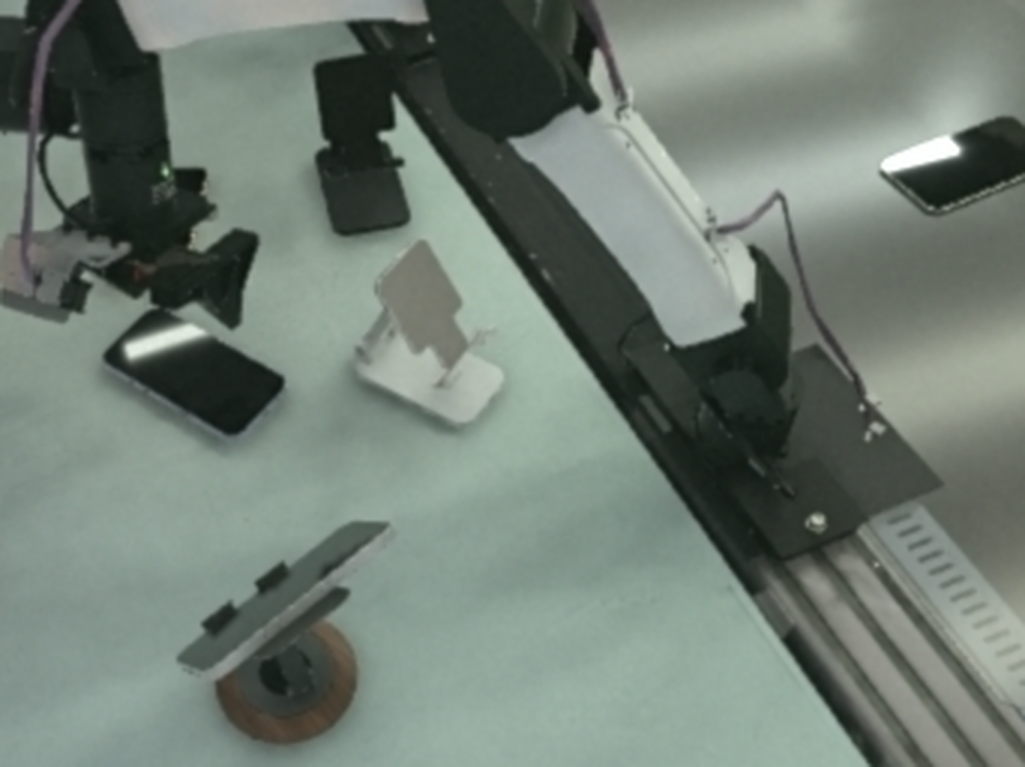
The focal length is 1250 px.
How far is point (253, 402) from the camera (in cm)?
96.4
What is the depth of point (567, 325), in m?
1.00
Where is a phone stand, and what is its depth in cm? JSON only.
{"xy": [310, 651], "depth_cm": 83.0}
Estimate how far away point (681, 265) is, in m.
0.76
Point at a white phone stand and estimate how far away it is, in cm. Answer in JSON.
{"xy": [430, 358], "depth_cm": 98.3}
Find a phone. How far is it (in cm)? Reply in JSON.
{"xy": [349, 549], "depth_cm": 76.0}
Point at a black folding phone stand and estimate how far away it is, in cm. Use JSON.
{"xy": [364, 163], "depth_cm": 106.4}
